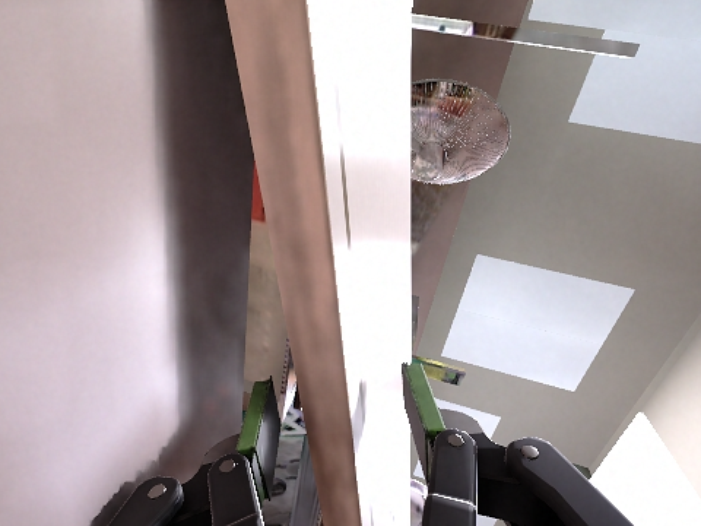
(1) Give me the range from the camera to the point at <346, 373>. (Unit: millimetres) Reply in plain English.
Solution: The point at <346, 373> sits 119 mm from the camera.
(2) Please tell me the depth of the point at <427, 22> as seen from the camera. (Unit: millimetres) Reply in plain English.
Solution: The camera sees the point at <427, 22> at a depth of 1546 mm.
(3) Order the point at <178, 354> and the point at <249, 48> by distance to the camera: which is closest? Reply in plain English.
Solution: When the point at <178, 354> and the point at <249, 48> are compared by distance to the camera, the closer is the point at <249, 48>.
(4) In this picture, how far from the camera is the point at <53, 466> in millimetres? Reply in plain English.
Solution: The point at <53, 466> appears at a camera distance of 77 mm.
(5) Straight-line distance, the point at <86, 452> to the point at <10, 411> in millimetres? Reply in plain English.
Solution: The point at <86, 452> and the point at <10, 411> sit about 29 mm from each other.
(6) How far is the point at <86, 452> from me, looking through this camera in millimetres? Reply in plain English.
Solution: Looking through the camera, the point at <86, 452> is about 86 mm away.
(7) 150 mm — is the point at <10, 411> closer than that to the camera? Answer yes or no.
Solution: yes
